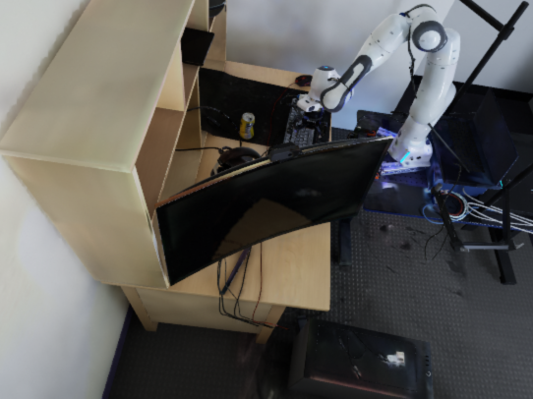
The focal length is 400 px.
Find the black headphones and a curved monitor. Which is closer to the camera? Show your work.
Black headphones: at (237, 152), depth ≈ 137.7 cm
Curved monitor: at (339, 167), depth ≈ 124.3 cm
Compare the depths: 124.3 < 137.7
Closer: curved monitor
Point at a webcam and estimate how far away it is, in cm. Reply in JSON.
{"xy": [286, 149], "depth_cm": 107.0}
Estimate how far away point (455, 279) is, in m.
2.41
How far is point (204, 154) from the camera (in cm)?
173.4
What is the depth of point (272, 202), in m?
1.25
